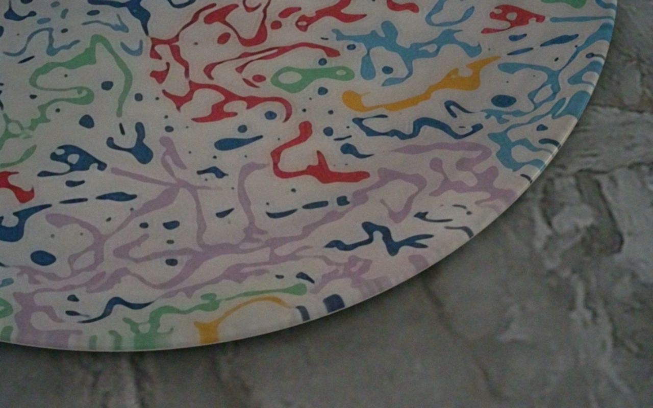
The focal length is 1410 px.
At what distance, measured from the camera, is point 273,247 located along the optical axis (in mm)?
334

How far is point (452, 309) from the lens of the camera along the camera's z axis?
1.093ft

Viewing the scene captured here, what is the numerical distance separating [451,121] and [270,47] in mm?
52

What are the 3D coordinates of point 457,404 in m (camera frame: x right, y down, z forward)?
(0.030, 0.045, 0.320)

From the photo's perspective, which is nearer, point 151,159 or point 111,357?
point 111,357

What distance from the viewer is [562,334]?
0.330 m

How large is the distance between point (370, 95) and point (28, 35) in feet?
0.298

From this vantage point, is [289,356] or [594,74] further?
[594,74]

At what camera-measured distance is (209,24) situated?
0.371m

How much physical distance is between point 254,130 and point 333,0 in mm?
48

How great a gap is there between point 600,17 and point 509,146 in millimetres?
47

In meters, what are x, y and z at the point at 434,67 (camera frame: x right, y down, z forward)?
(0.028, -0.035, 0.366)

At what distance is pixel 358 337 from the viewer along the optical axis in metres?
0.329

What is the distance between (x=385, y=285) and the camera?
1.049 feet

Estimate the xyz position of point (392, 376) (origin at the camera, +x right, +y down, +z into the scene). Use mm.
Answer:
(15, 39, 323)

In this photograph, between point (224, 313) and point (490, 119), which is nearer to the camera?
point (224, 313)

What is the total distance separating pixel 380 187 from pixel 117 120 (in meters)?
0.069

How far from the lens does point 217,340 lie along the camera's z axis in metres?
0.312

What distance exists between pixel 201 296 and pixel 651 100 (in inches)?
5.17

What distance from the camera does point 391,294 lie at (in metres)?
0.335

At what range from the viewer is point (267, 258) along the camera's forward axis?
0.331 meters
